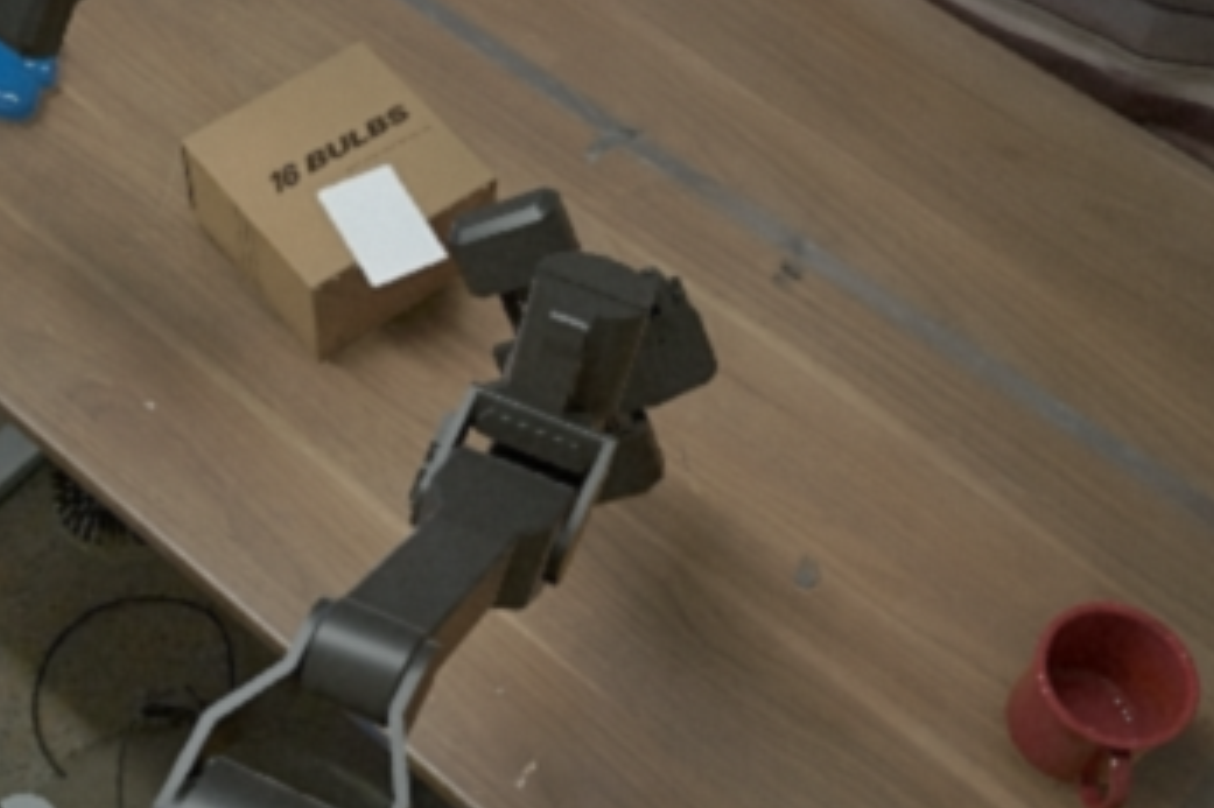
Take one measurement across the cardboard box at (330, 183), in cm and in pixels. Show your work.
Physical size: about 17.6 cm
Edge pixels: (255, 98), (427, 293)
Apparent size = sqrt((427 - 255)^2 + (293 - 98)^2) = 260 px
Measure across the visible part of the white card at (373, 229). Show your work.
Physical size: about 5.4 cm
Edge pixels: (349, 245), (416, 204)
Apparent size = sqrt((416 - 349)^2 + (245 - 204)^2) = 79 px
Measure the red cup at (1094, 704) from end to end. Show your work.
Physical size: about 11.0 cm
Edge pixels: (1042, 773), (1158, 622)
Apparent size = sqrt((1158 - 1042)^2 + (773 - 622)^2) = 190 px
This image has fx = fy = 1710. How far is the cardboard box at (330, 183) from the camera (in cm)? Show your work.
Depth = focal length * physical size / apparent size = 1710 * 17.6 / 260 = 115.8 cm
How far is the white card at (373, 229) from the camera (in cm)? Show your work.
Depth = focal length * physical size / apparent size = 1710 * 5.4 / 79 = 116.9 cm
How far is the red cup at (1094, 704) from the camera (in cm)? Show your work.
Depth = focal length * physical size / apparent size = 1710 * 11.0 / 190 = 99.0 cm
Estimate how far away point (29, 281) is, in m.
1.199
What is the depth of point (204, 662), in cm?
201.4
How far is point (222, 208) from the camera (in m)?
1.152
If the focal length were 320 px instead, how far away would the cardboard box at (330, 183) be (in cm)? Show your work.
Depth = focal length * physical size / apparent size = 320 * 17.6 / 260 = 21.7 cm
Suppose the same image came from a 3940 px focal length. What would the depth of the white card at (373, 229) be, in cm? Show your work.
Depth = focal length * physical size / apparent size = 3940 * 5.4 / 79 = 269.3 cm
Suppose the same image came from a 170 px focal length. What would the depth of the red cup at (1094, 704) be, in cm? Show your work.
Depth = focal length * physical size / apparent size = 170 * 11.0 / 190 = 9.8 cm
